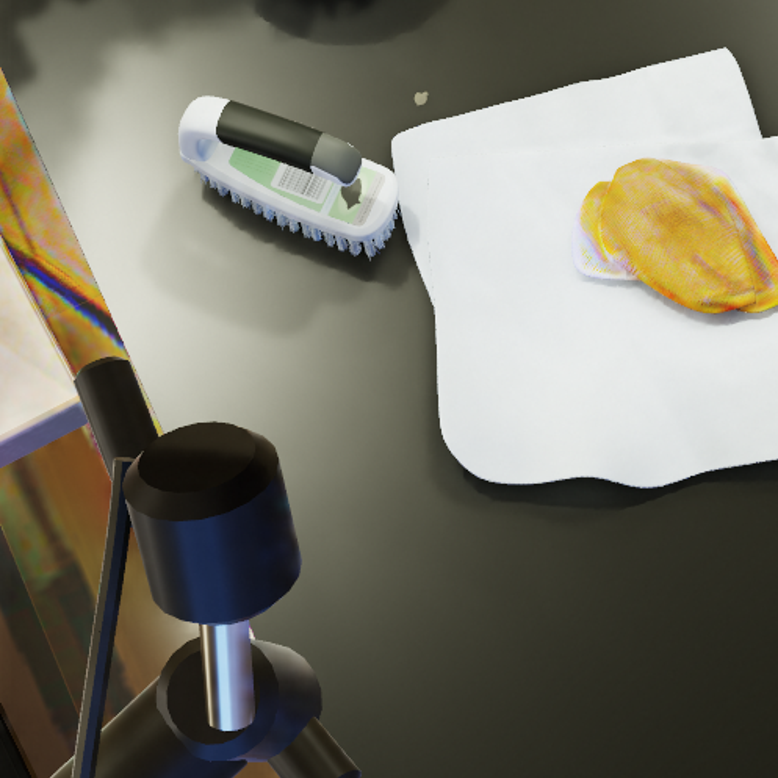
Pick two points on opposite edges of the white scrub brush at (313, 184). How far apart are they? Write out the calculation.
Real size ≈ 10.6 cm
Edges: (180, 123), (394, 221)
Size in the image = √((394 − 180)² + (221 − 123)²) = 235 px
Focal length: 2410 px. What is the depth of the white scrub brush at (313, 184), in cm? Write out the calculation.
Distance from the camera = focal length × real size ÷ size in the image = 2410 × 10.6 ÷ 235 = 108.7 cm
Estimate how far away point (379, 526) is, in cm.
107.9
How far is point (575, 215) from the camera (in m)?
1.123
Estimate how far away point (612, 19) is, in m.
1.165
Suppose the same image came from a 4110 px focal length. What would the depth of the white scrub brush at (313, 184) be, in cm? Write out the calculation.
Distance from the camera = focal length × real size ÷ size in the image = 4110 × 10.6 ÷ 235 = 185.4 cm
